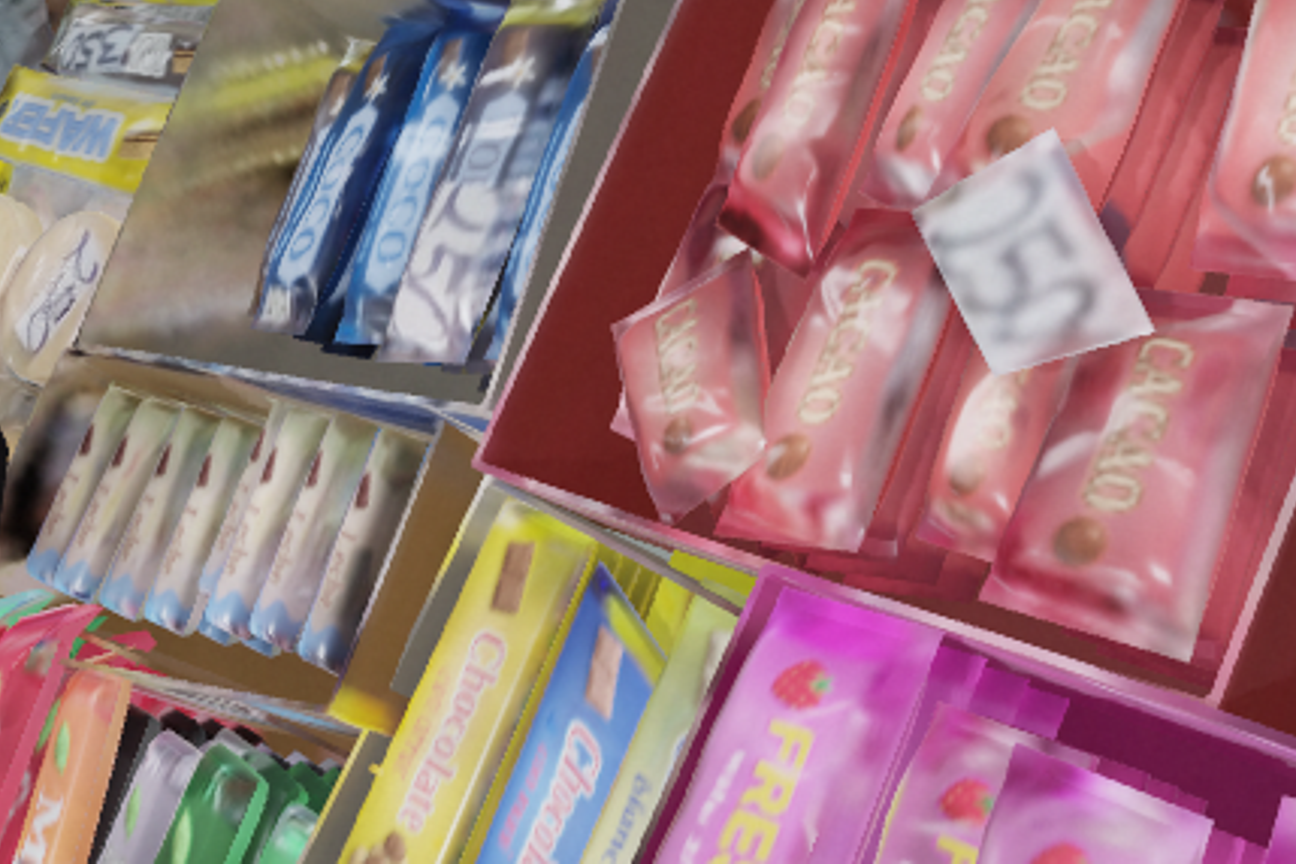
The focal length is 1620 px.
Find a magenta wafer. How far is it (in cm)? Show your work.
Location: (756, 765)
Endpoints: (718, 716), (890, 782)
Apparent span = √((890 - 718)² + (782 - 716)²) = 184 px
Physical span ≈ 3.4 cm
Depth = focal length · physical span / apparent span = 1620 · 3.4 / 184 = 29.9 cm
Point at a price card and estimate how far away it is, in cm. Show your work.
Location: (1019, 234)
Endpoints: (957, 302), (1102, 229)
Apparent span = √((1102 - 957)² + (302 - 229)²) = 162 px
Physical span ≈ 2.9 cm
Depth = focal length · physical span / apparent span = 1620 · 2.9 / 162 = 29.0 cm
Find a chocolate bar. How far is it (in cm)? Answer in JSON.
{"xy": [484, 714], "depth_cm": 37.6}
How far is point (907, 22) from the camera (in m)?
0.356
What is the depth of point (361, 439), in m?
0.415
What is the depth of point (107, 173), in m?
0.531
